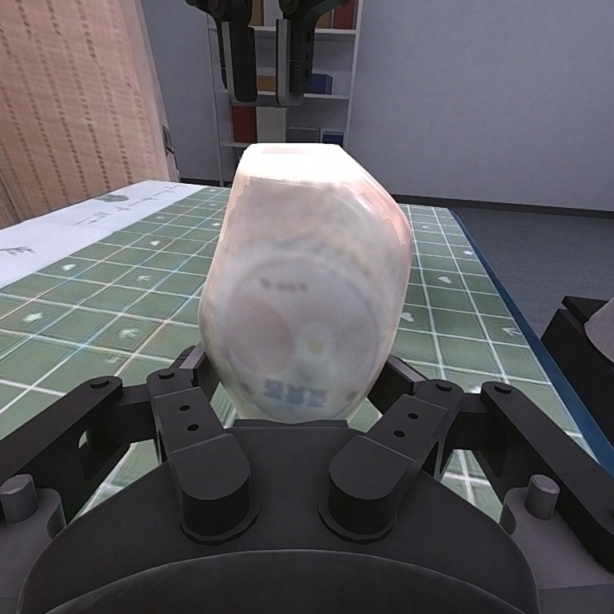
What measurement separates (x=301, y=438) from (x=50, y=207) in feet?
3.444

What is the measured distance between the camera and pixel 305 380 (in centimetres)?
11.4

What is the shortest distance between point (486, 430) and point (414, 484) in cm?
4.9

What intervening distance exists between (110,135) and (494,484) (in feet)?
3.113

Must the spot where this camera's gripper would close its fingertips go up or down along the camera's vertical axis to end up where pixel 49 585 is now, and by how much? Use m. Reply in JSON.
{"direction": "down", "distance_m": 0.017}

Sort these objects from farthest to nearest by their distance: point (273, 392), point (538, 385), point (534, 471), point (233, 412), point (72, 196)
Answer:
point (72, 196) → point (538, 385) → point (233, 412) → point (273, 392) → point (534, 471)

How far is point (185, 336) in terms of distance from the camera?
28.0cm

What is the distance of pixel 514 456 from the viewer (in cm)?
8.5

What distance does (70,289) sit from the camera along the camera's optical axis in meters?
0.334

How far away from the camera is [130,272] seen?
37.1 centimetres

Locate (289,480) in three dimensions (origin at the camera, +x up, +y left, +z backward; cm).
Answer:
(-3.6, 0.4, -6.6)

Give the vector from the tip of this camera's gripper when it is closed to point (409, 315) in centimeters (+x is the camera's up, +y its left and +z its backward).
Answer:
(1.5, -11.1, -17.0)

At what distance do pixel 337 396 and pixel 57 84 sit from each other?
0.943 meters

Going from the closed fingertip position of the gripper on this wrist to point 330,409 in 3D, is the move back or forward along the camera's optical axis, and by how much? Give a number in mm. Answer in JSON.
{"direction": "back", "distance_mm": 29}

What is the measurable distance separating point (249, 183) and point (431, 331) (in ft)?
0.851

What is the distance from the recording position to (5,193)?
804 millimetres

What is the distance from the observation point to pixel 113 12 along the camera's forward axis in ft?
2.054

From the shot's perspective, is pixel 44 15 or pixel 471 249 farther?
pixel 44 15

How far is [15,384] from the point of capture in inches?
8.91

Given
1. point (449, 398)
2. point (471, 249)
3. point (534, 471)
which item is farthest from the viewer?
point (471, 249)

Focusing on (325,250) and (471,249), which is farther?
(471,249)

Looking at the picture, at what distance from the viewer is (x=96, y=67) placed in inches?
26.51

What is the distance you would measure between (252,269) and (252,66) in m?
0.175

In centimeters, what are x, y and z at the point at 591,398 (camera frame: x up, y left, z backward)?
(-8.3, -25.8, -28.8)

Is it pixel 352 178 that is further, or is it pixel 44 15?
pixel 44 15

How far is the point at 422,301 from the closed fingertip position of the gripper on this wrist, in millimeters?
237

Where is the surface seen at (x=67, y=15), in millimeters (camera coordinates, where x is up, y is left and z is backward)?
(574, 472, -625)
